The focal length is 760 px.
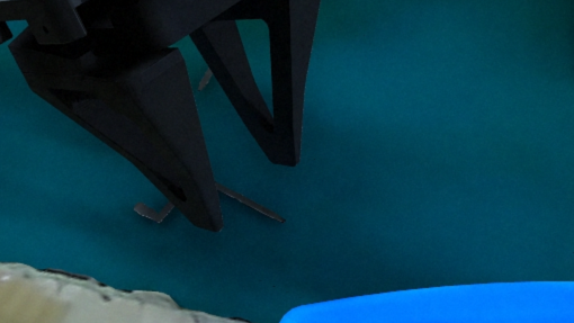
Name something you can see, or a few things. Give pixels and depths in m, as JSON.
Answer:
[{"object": "metal strip", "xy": [281, 220], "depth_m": 0.288}]

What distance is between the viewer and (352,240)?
0.286 metres

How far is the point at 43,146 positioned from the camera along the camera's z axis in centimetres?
31.1

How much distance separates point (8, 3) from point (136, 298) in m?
0.110

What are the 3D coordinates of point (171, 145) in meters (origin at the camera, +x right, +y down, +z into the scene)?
(-0.034, -0.005, 0.225)

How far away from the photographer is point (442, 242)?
0.287 m

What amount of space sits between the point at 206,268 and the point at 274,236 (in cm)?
2.9

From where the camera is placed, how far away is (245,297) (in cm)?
26.7

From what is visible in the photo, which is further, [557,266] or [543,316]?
[557,266]

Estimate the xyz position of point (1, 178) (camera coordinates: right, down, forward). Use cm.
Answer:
(-11.4, 0.7, 29.8)

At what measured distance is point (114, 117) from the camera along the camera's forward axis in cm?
25.6

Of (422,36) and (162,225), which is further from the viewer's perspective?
(422,36)

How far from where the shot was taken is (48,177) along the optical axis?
0.984ft

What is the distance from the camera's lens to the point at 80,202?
0.959 feet

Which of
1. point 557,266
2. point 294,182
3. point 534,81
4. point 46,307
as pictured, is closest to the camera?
point 46,307

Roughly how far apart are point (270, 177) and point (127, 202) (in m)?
0.057

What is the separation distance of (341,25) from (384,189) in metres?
0.104

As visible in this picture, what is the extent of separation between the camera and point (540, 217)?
11.70 inches
